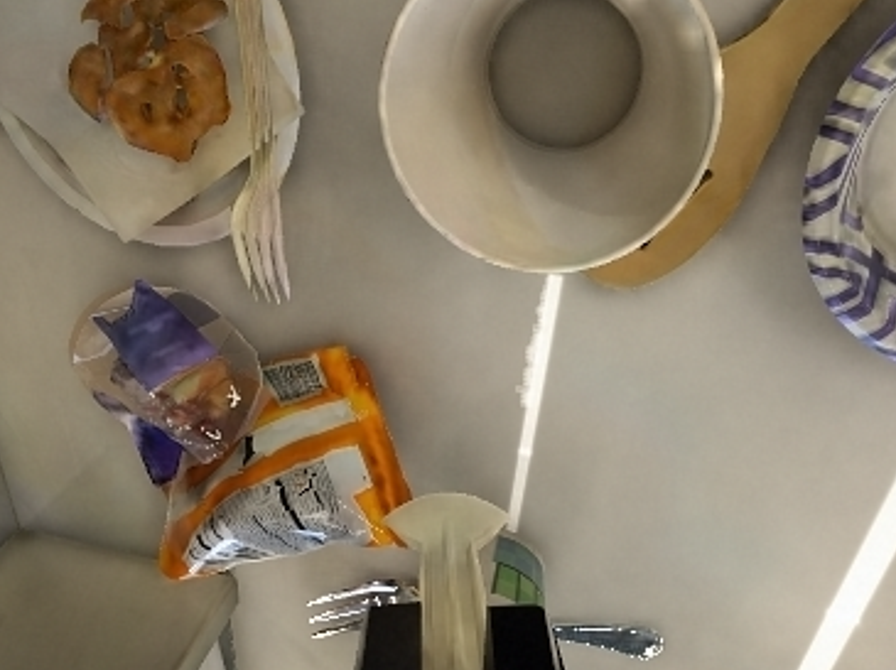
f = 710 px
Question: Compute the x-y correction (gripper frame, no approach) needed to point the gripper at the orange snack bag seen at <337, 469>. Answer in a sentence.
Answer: To center the orange snack bag seen at <337, 469> on the tool axis, the gripper moves 5.3 cm left and 12.5 cm down.

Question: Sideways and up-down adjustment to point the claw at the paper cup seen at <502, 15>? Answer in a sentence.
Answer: Lining up the fingers on the paper cup seen at <502, 15> means moving them 2.0 cm right and 6.9 cm up.

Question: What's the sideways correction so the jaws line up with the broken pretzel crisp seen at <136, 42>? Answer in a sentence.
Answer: The left-right offset of the broken pretzel crisp seen at <136, 42> with respect to the end effector is 13.1 cm left.

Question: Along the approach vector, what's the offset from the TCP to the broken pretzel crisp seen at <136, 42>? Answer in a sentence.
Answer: The gripper's remaining advance to be level with the broken pretzel crisp seen at <136, 42> is 27.4 cm.

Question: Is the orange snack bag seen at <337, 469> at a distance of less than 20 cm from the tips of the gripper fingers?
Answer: no

